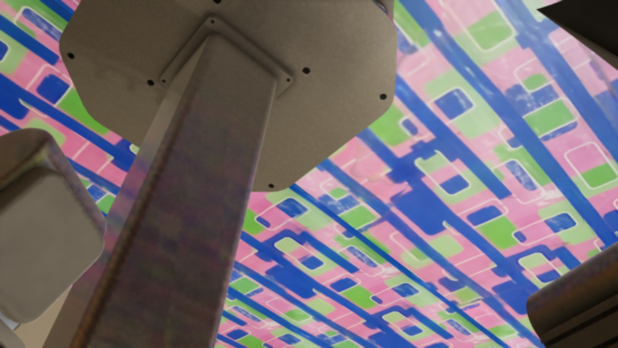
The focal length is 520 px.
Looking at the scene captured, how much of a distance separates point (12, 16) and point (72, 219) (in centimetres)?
152.4

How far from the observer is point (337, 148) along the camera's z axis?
39.98 inches

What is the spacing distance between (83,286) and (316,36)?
521 millimetres

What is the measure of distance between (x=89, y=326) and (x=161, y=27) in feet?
1.808

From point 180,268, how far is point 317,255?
1.410 metres

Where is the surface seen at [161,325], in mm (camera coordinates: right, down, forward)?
(-147, 150, 515)

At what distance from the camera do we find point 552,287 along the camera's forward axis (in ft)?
0.305

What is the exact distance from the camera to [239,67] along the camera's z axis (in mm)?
836

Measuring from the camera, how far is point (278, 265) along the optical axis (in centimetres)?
201.4

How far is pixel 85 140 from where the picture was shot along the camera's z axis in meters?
1.638

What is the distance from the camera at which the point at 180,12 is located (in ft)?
2.760

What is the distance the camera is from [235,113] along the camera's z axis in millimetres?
767

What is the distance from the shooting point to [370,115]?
3.124ft

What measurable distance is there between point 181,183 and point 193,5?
349 mm

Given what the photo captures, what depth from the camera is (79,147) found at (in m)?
1.663

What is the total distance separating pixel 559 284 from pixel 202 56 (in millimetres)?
762

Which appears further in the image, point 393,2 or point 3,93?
point 3,93

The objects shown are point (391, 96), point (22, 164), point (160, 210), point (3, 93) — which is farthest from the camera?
point (3, 93)

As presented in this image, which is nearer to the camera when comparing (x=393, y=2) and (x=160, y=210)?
(x=160, y=210)

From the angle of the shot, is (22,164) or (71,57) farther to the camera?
(71,57)

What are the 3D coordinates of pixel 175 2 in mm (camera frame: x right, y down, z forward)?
(-215, -275, 830)

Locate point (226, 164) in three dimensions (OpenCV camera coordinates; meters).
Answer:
(-0.112, -0.013, 0.698)

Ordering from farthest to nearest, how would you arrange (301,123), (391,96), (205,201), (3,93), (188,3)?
1. (3,93)
2. (301,123)
3. (391,96)
4. (188,3)
5. (205,201)
